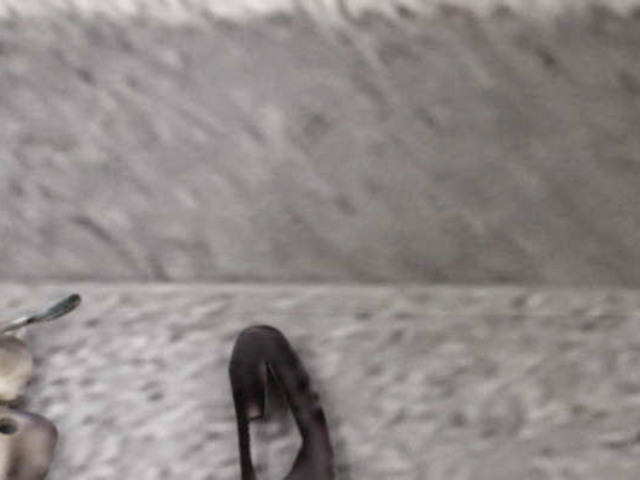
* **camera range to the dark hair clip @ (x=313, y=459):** 40.0 cm
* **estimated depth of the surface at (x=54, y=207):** 45.3 cm
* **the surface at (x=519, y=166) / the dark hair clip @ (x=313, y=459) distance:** 7.9 cm
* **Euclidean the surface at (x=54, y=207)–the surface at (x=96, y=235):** 1.1 cm
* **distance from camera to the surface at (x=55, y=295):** 46.0 cm
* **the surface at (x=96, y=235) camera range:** 45.7 cm
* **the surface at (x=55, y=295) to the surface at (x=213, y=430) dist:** 6.0 cm
